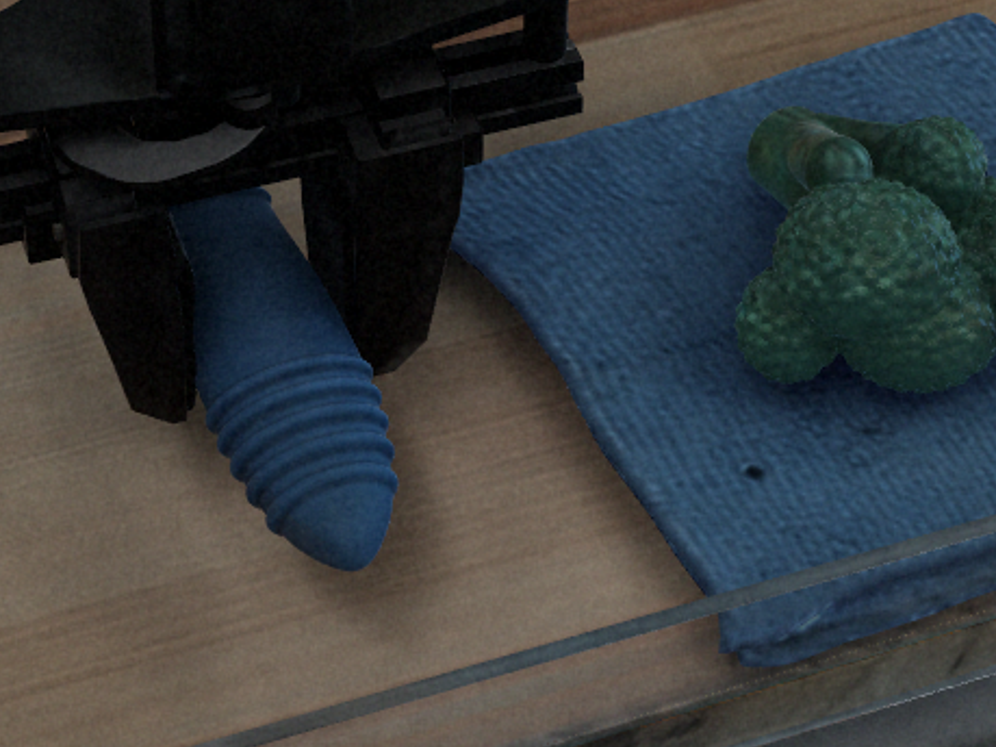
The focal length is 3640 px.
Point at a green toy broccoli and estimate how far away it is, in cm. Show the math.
Pixel: (892, 287)
Endpoints: (890, 388), (909, 122)
Size in pixels = √((909 - 890)² + (388 - 122)²) = 267 px
Physical size ≈ 4.2 cm
Distance from the camera = focal length × physical size / size in pixels = 3640 × 4.2 / 267 = 57.3 cm
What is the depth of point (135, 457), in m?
0.560
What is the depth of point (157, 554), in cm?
54.5
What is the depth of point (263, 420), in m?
0.516
